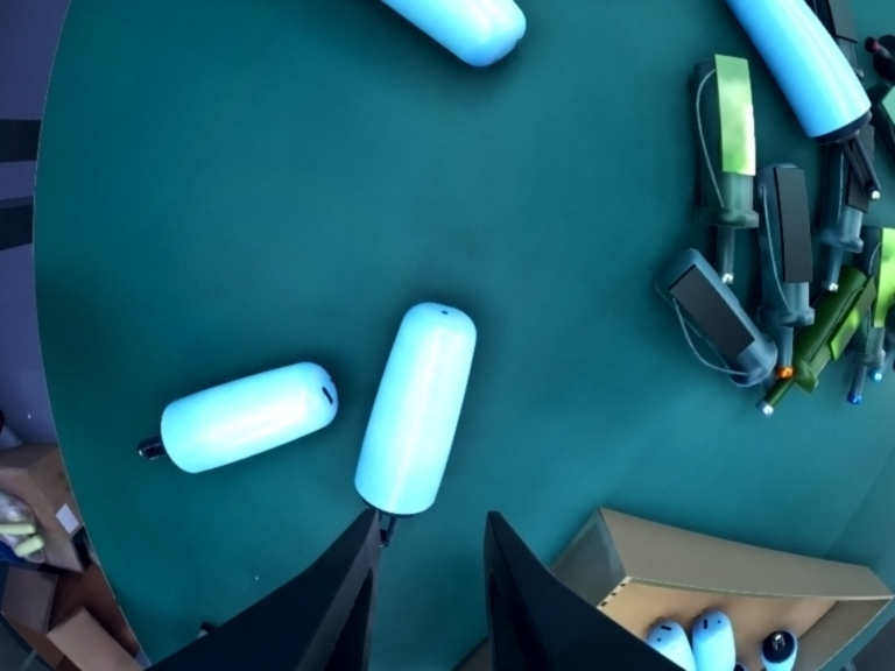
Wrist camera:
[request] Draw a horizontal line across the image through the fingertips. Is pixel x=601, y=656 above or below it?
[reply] below
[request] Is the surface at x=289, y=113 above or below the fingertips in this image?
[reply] above
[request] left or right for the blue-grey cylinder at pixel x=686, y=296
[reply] right
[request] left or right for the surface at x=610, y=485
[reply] right
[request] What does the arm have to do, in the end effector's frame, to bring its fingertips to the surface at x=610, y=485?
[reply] right 0.096 metres, down 0.074 metres and forward 0.099 metres
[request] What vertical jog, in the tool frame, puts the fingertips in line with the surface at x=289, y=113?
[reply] up 0.117 metres
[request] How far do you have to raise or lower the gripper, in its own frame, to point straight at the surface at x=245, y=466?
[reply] down 0.069 metres
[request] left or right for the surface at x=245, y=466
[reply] left
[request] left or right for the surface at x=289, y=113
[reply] left
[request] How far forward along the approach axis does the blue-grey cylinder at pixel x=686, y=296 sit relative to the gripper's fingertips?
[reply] 0.077 metres
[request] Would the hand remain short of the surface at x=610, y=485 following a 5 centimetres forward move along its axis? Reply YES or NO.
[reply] YES
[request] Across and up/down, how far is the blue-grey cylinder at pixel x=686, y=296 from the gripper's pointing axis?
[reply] right 0.104 metres and up 0.041 metres
